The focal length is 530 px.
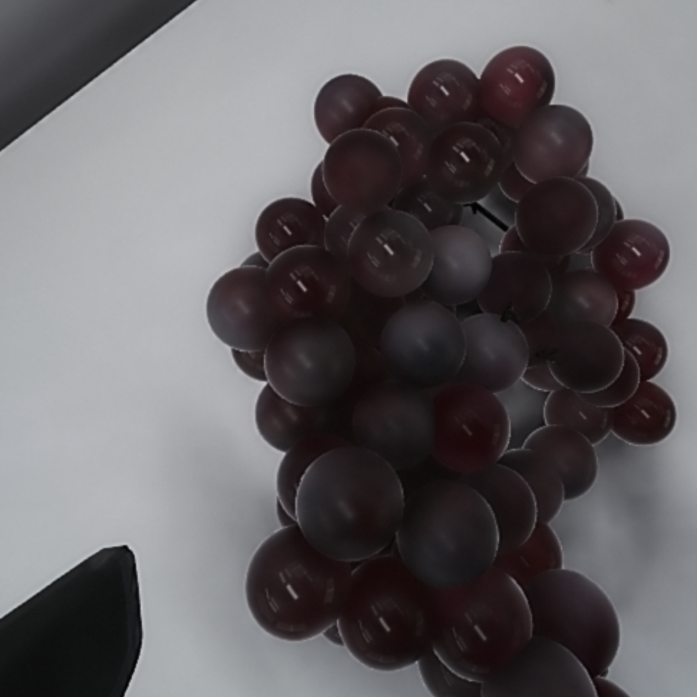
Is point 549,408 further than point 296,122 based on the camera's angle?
No

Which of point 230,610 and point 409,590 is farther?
point 230,610

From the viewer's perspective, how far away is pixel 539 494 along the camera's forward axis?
122 millimetres

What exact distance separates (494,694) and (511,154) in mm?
117

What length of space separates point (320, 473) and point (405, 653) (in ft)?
0.116

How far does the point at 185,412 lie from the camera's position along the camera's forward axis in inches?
6.70

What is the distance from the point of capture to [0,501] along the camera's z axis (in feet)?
0.571

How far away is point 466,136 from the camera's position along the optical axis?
116mm

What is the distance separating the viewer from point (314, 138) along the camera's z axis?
0.171 m

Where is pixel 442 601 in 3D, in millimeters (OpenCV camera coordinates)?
(17, 44, 94)

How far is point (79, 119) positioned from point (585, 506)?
0.672ft

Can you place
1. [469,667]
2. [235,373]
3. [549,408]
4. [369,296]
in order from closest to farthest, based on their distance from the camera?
[469,667], [369,296], [549,408], [235,373]

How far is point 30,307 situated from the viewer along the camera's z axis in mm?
176

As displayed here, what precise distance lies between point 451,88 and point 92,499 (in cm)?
15.8

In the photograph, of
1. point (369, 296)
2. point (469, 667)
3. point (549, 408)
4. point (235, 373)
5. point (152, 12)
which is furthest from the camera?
point (152, 12)

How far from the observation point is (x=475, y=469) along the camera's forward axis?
11.1cm

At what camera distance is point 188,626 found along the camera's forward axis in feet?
0.549

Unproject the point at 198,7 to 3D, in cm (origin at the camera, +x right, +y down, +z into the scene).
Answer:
(-5.1, -11.6, 17.6)

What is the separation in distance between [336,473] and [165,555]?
0.345 feet

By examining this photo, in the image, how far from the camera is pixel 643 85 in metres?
0.162

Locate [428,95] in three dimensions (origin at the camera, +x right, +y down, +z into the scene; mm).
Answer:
(19, -62, 124)

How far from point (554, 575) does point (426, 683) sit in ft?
0.104

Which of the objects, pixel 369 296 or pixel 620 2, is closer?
pixel 369 296
